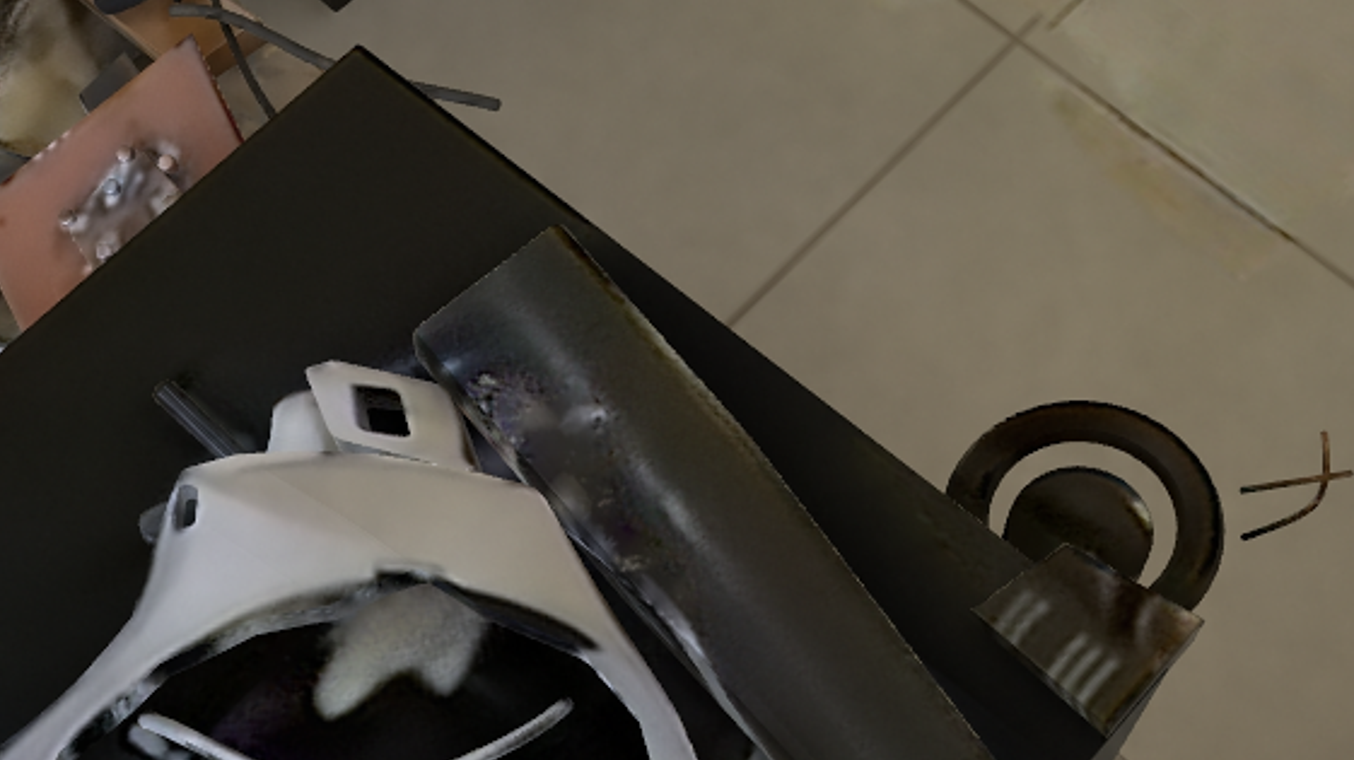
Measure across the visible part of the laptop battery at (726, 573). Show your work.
Real size ≈ 4.4 cm
Edge pixels: (656, 634), (803, 508)
Size in the image = sqrt((803 - 656)^2 + (634 - 508)^2) = 194 px
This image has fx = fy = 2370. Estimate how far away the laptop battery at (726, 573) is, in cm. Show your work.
Depth = focal length * real size / size in the image = 2370 * 4.4 / 194 = 53.8 cm
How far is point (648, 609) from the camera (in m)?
0.53
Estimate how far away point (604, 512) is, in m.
0.54
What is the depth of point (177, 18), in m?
0.76
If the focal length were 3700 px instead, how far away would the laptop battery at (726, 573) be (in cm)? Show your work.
Depth = focal length * real size / size in the image = 3700 * 4.4 / 194 = 83.9 cm
